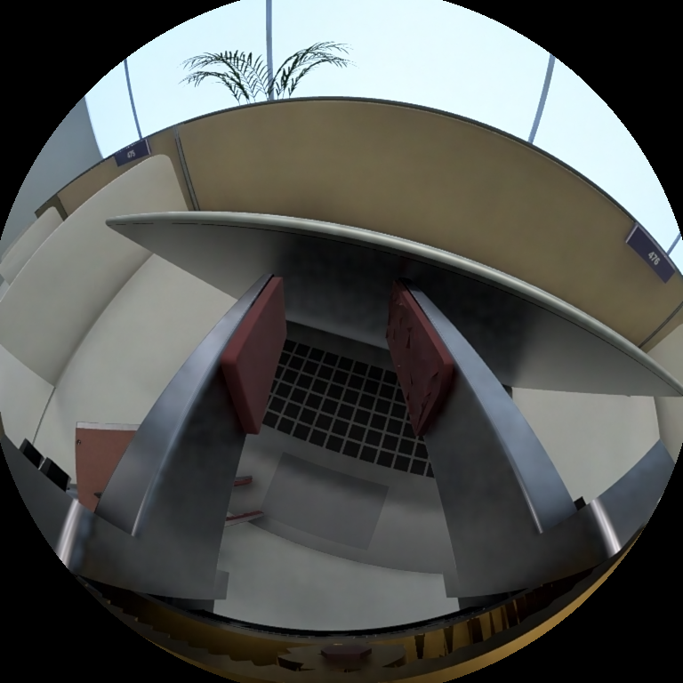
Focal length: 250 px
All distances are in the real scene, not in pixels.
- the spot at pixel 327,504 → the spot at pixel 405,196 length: 49 centimeters
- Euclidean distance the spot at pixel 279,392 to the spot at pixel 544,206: 53 centimeters
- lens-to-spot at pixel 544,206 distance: 29 centimeters
